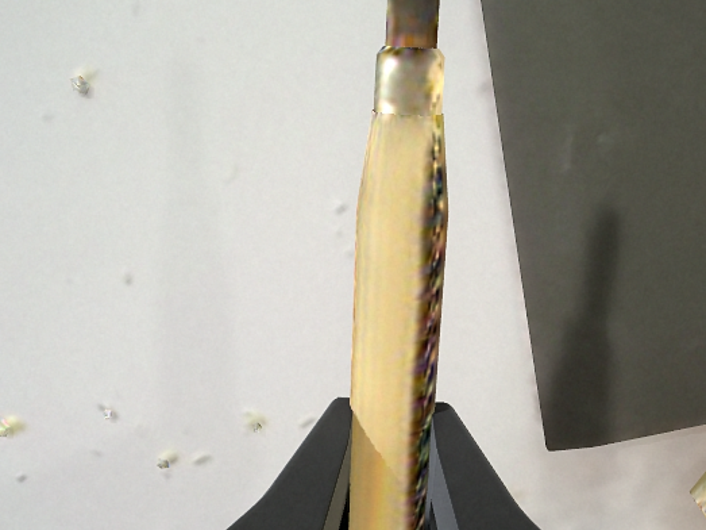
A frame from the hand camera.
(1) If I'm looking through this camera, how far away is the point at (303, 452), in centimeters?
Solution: Maybe 9 centimeters.
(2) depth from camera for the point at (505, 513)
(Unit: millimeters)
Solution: About 77 millimeters.
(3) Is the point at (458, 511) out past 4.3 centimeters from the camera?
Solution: Yes.
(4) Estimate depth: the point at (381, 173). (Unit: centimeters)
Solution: 9 centimeters.
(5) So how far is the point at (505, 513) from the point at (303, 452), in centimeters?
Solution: Roughly 3 centimeters in a straight line.
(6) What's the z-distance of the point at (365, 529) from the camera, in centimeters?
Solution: Somewhere near 11 centimeters.
